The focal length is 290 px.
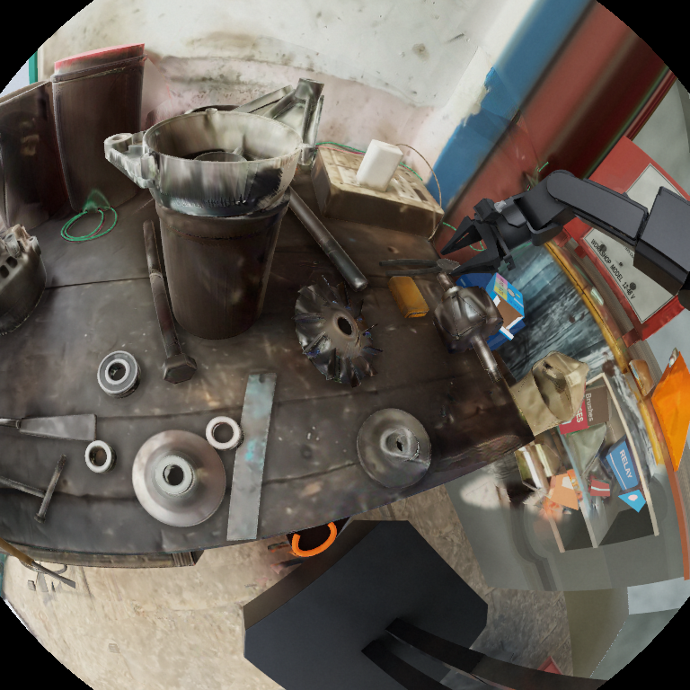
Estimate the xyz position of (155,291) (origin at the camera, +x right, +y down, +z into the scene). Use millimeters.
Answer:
(-185, -52, 243)

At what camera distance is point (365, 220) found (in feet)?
1.432

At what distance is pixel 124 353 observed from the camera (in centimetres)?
20.7

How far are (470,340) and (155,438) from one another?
0.334 meters

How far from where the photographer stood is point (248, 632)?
438 mm

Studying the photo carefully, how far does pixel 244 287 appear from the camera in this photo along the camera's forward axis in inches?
8.64

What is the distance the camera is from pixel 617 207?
0.725ft

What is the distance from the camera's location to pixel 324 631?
0.494 metres

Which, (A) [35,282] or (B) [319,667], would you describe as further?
(B) [319,667]

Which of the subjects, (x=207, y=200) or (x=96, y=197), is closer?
(x=207, y=200)

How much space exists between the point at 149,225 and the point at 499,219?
1.580ft

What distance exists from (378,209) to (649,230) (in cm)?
38.7

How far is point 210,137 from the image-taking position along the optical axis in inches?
7.22

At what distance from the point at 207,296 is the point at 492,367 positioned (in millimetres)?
294

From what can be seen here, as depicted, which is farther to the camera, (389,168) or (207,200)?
(389,168)

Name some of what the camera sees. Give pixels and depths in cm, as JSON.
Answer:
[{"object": "beige electrical box", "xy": [389, 211], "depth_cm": 42.8}, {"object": "dark alternator fan", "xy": [337, 360], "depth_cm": 26.3}, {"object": "grey alternator housing", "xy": [228, 157], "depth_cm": 18.1}, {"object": "steel alternator rotor", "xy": [460, 312], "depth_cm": 29.9}, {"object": "metal pulley", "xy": [208, 467], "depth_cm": 19.5}, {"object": "dark brown metal cylinder", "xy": [229, 296], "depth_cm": 21.8}]

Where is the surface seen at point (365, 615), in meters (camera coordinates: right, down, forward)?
(0.054, 0.719, 0.545)

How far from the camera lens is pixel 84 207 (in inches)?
10.37
